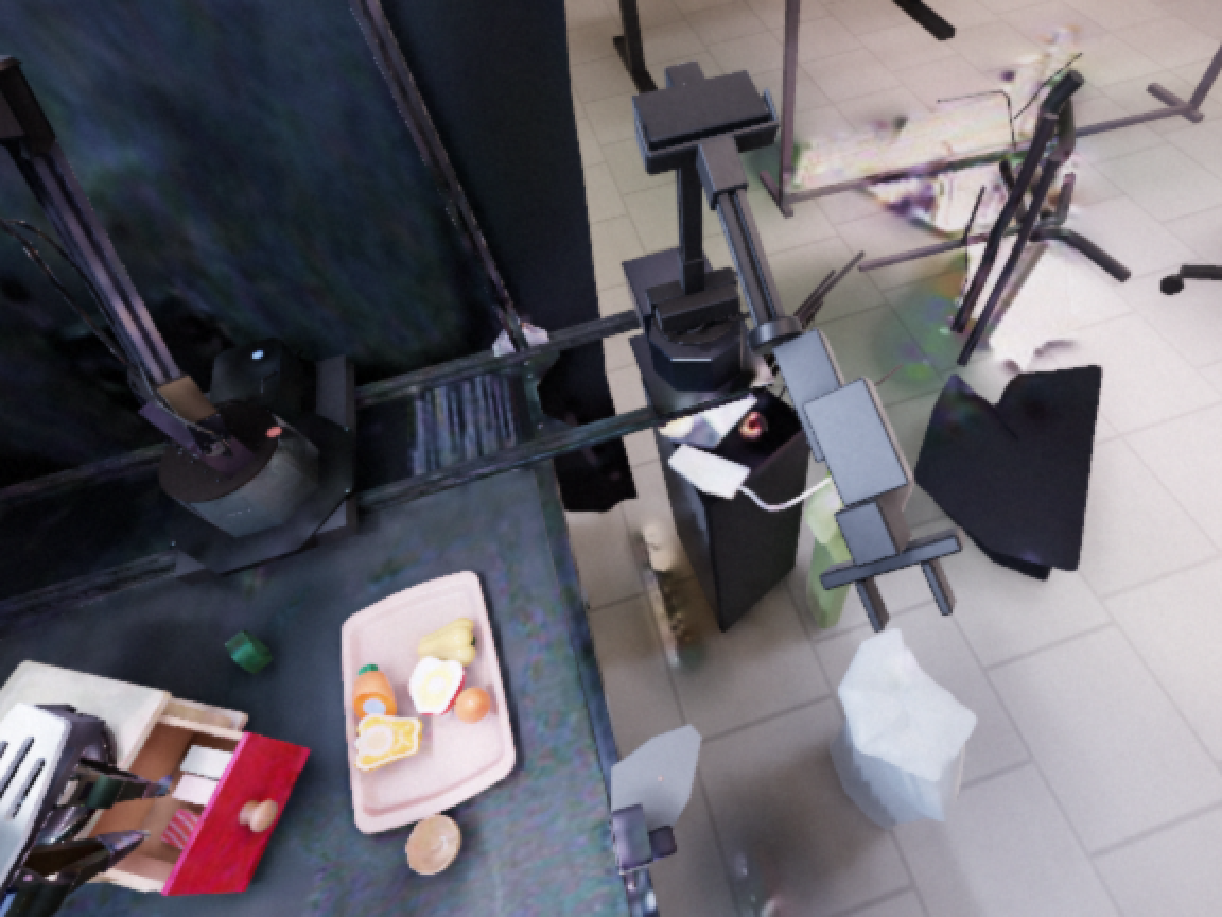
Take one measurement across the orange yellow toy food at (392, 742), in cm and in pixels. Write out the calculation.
Actual span ≈ 5.8 cm
Edges: (354, 742), (420, 742)
Span in the image = 420 - 354 = 66 px
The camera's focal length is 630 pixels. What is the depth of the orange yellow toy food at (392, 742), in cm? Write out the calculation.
Distance = focal length × actual span / span in the image = 630 × 5.8 / 66 = 55.4 cm
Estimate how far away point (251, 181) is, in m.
0.619
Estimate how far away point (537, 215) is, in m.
0.749
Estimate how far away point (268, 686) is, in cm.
64.8
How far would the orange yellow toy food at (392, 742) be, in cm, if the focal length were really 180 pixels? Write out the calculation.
Distance = focal length × actual span / span in the image = 180 × 5.8 / 66 = 15.8 cm
